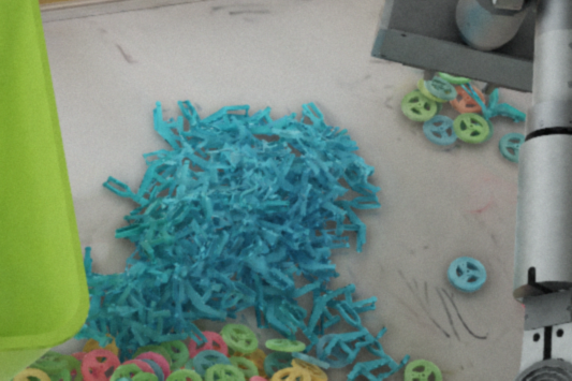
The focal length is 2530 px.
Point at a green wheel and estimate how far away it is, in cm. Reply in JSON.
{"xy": [427, 116], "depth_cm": 210.7}
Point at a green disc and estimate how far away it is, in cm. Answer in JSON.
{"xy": [434, 368], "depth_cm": 195.8}
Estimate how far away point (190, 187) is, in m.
2.01
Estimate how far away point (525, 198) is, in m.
1.65
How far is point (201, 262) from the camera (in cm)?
194.1
